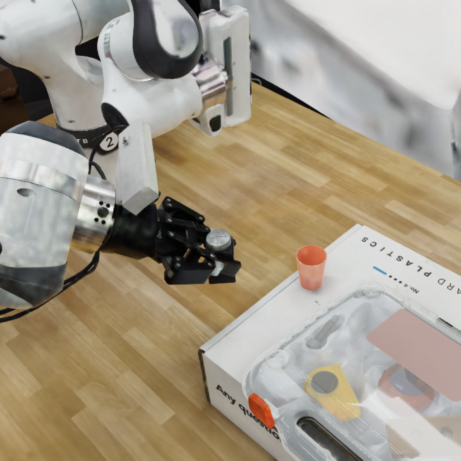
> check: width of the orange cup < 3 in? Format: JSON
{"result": true}
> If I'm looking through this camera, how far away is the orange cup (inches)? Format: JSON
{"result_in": 37}
